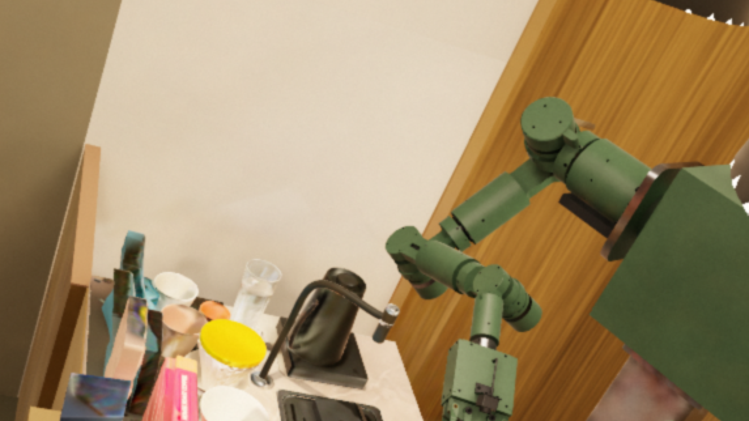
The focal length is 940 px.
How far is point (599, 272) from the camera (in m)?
2.588
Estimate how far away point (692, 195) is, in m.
1.408
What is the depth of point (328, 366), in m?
1.687
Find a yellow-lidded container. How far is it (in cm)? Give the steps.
Location: (225, 351)
Edges: (200, 356), (266, 348)
Apparent size = √((266 − 200)² + (356 − 348)²) = 66 px
True size ≈ 10.2 cm
Depth = focal length × true size / apparent size = 940 × 10.2 / 66 = 145.3 cm
